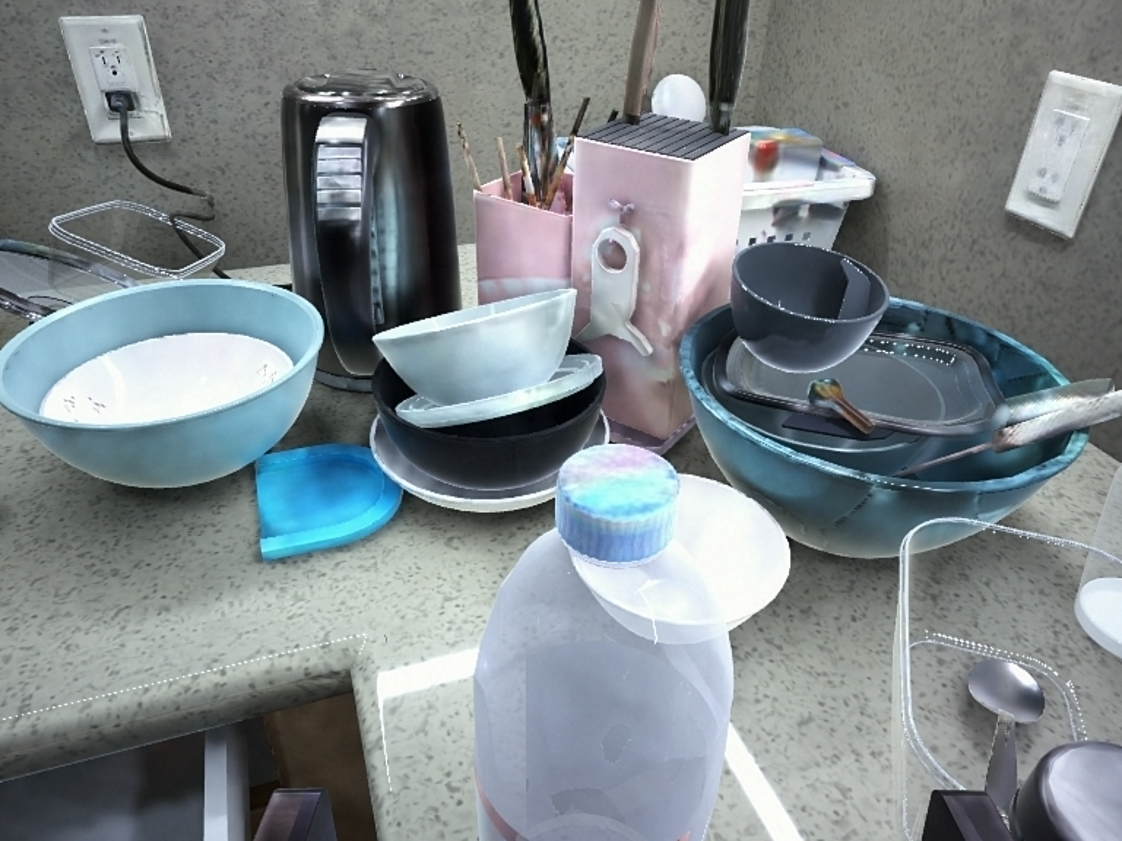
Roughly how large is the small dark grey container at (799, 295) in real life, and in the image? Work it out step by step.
Actual span ≈ 10.1 cm
Edge pixels: (732, 306), (887, 306)
Apparent span = 887 - 732 = 155 px
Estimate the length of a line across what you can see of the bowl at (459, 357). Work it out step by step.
Actual span ≈ 12.4 cm
Edge pixels: (396, 372), (570, 331)
Apparent span = sqrt((570 - 396)^2 + (372 - 331)^2) = 179 px
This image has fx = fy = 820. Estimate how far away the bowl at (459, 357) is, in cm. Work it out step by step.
Distance = focal length * actual span / apparent span = 820 * 12.4 / 179 = 56.8 cm
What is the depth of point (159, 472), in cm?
53.9
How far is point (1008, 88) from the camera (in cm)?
69.7
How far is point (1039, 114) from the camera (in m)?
0.668
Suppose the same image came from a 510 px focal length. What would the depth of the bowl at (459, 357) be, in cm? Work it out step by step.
Distance = focal length * actual span / apparent span = 510 * 12.4 / 179 = 35.3 cm
